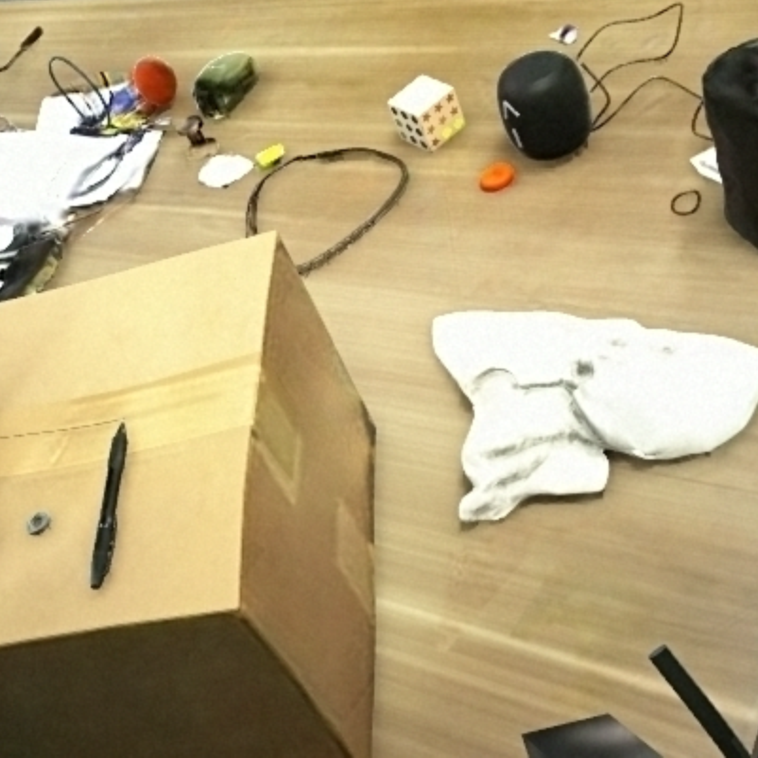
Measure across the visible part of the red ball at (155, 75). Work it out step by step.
True size ≈ 6.4 cm
Edges: (155, 57), (155, 103)
Size in the image = 103 - 57 = 46 px
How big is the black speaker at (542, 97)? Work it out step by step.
True size ≈ 11.9 cm
Edges: (531, 51), (558, 158)
Size in the image = √((558 - 531)² + (158 - 51)²) = 110 px
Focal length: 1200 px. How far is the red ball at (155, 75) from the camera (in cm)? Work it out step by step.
Depth = focal length × true size / size in the image = 1200 × 6.4 / 46 = 167.0 cm
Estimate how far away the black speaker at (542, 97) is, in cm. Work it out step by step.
Depth = focal length × true size / size in the image = 1200 × 11.9 / 110 = 129.8 cm
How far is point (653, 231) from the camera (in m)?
1.189
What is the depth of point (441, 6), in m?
1.629
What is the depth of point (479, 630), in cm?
95.7
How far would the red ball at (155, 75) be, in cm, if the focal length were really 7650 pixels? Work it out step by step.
Depth = focal length × true size / size in the image = 7650 × 6.4 / 46 = 1064.3 cm
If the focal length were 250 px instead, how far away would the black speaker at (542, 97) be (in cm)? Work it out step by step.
Depth = focal length × true size / size in the image = 250 × 11.9 / 110 = 27.0 cm
